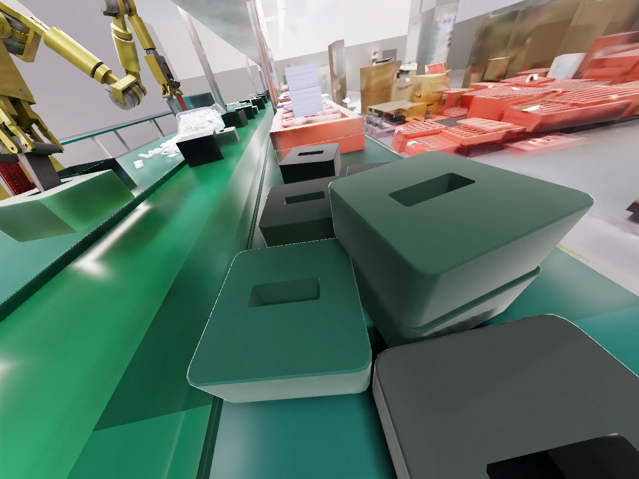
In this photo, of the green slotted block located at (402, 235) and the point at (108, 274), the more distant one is the point at (108, 274).
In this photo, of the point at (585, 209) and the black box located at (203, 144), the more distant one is the black box located at (203, 144).
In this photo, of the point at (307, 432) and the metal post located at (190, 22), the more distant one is the metal post located at (190, 22).
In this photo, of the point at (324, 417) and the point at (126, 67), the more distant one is the point at (126, 67).
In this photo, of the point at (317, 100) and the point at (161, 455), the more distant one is the point at (317, 100).
